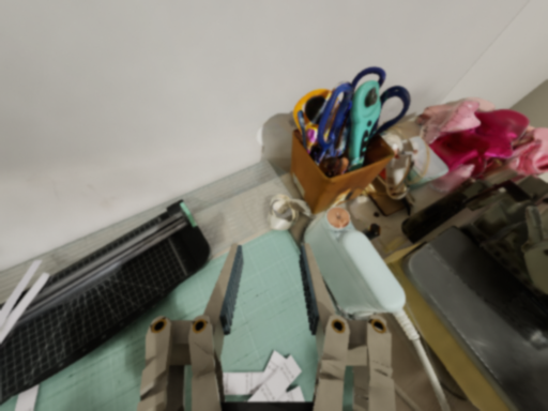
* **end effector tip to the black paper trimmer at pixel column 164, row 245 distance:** 27.8 cm
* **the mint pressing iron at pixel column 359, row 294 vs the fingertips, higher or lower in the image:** lower
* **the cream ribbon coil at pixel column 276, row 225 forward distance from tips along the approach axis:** 17.9 cm
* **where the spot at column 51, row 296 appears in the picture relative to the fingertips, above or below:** below
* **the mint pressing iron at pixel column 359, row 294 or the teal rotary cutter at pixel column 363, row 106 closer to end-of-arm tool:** the mint pressing iron
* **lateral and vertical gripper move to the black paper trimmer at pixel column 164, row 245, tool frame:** left: 20.1 cm, then down: 12.3 cm
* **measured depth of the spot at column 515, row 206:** 25.7 cm
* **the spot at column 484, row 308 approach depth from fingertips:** 2.1 cm
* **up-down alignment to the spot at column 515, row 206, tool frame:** down: 2.2 cm
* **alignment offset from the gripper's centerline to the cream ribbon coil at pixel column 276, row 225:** right: 0.8 cm, then down: 10.1 cm
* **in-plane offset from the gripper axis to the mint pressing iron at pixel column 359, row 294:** right: 11.7 cm, then down: 11.9 cm
